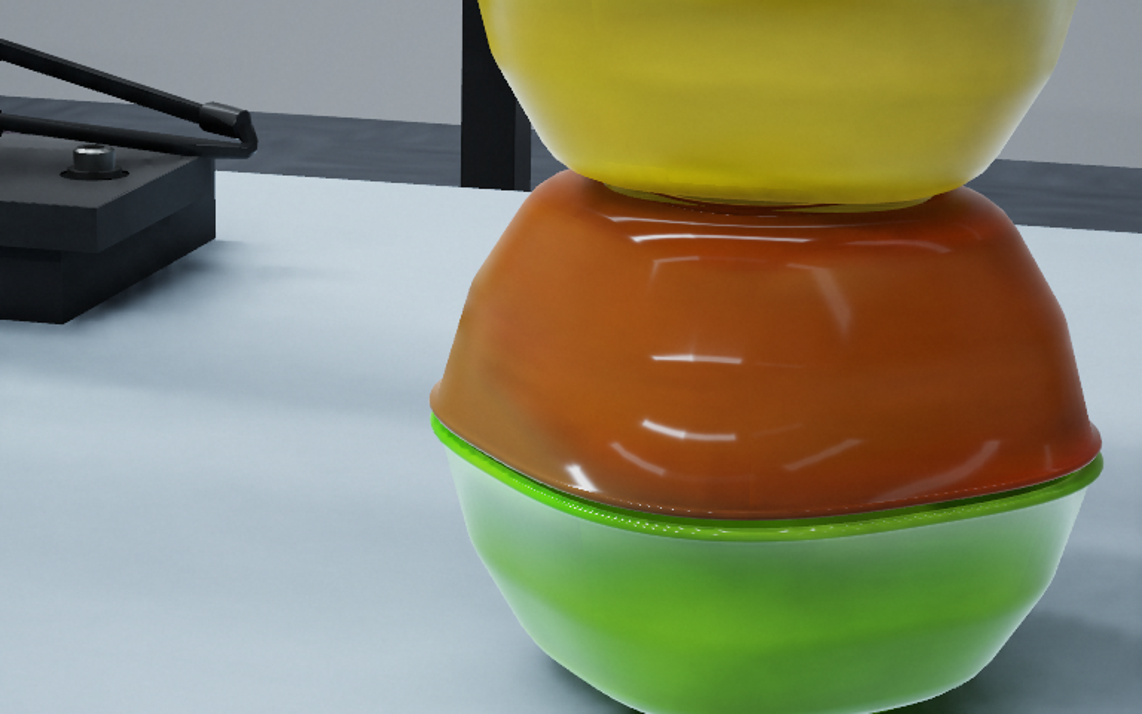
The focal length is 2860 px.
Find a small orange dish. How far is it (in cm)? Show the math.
Position in the image: (564, 383)
Edge pixels: (455, 335), (1076, 363)
Size in the image = √((1076 − 455)² + (363 − 335)²) = 622 px
True size ≈ 9.5 cm
Distance from the camera = focal length × true size ÷ size in the image = 2860 × 9.5 ÷ 622 = 43.7 cm
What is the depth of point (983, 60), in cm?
39.8
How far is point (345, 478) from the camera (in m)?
0.558
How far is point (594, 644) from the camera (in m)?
0.426
